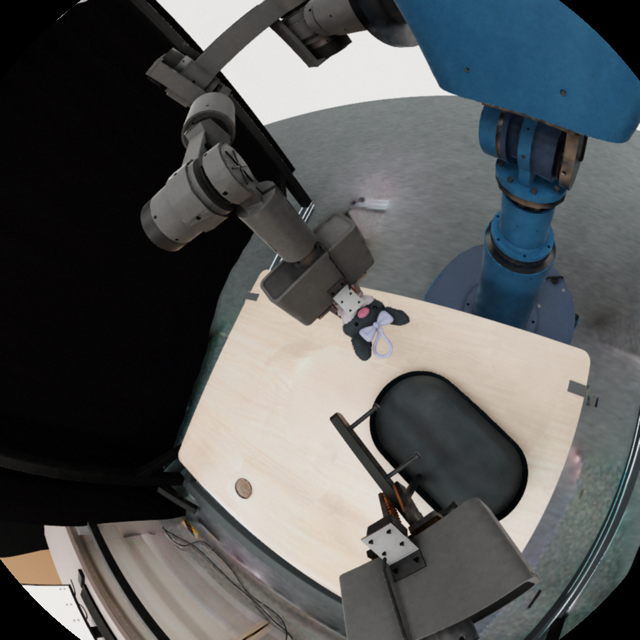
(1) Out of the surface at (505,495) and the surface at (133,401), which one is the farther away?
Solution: the surface at (133,401)
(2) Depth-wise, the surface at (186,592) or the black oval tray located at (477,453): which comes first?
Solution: the black oval tray located at (477,453)
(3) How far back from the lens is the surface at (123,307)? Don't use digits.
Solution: one thousand one hundred thirteen millimetres
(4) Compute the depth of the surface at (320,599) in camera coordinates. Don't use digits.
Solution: seven hundred forty-five millimetres
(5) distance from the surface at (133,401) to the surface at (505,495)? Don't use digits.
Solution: one thousand five hundred ninety-two millimetres
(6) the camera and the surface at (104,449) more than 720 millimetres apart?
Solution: yes
